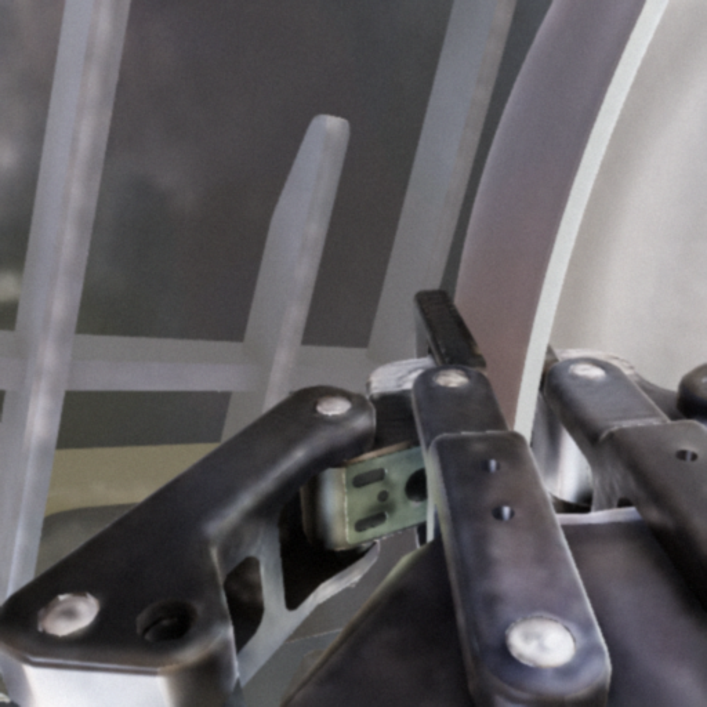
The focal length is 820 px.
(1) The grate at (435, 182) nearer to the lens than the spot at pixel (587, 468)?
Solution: no
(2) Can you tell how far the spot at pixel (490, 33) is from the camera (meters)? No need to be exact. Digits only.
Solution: 0.21
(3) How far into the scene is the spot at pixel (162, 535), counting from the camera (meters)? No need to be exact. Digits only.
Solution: 0.09
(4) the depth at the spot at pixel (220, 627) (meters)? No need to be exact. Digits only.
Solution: 0.08
